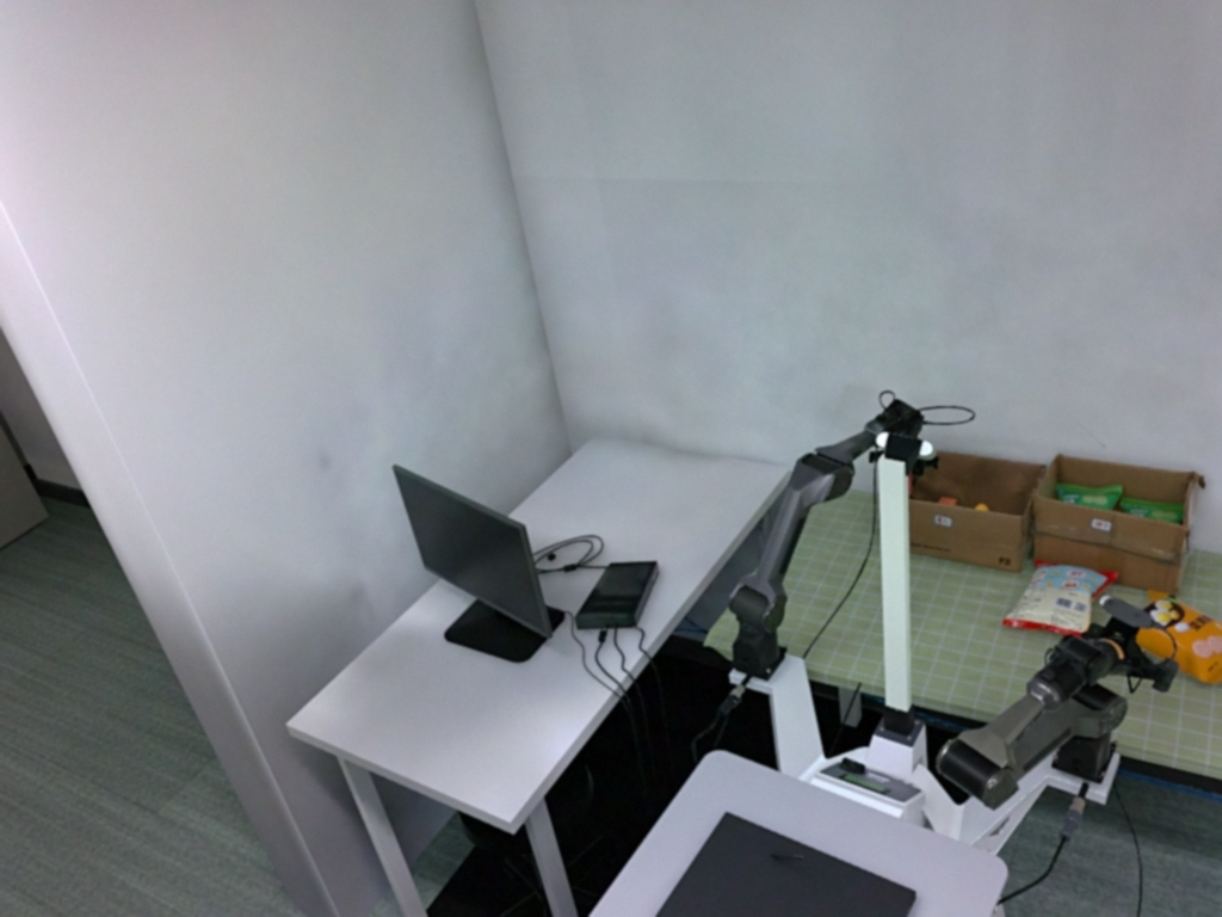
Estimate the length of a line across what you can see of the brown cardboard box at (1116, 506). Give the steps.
Actual span ≈ 23.4 cm
Opposite edges: (1105, 571), (1124, 463)
Span in pixels = sqrt((1124 - 1105)^2 + (571 - 463)^2) = 110 px
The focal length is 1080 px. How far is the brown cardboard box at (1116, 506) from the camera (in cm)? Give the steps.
Distance = focal length * actual span / span in pixels = 1080 * 23.4 / 110 = 229.7 cm
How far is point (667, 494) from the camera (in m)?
2.707
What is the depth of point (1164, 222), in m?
1.975
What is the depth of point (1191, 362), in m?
2.083
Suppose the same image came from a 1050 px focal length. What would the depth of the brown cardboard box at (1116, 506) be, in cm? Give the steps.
Distance = focal length * actual span / span in pixels = 1050 * 23.4 / 110 = 223.4 cm
